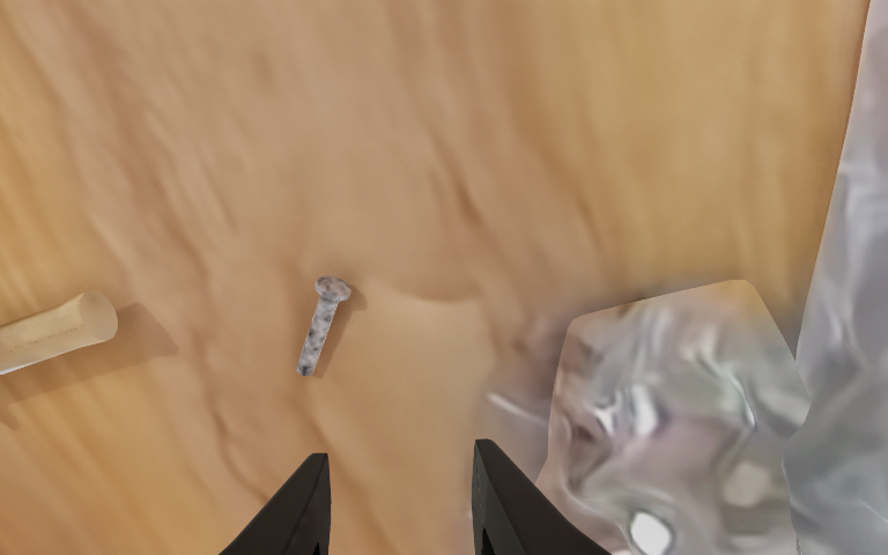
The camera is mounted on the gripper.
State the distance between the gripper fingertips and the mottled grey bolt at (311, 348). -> 5.3 cm.
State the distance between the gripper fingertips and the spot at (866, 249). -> 11.3 cm.
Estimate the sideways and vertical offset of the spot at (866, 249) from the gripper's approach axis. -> Right: 10.4 cm; up: 2.6 cm.
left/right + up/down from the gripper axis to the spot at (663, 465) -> Right: 5.9 cm; down: 2.1 cm.
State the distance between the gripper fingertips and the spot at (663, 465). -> 6.7 cm.
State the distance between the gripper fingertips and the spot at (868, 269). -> 11.2 cm.
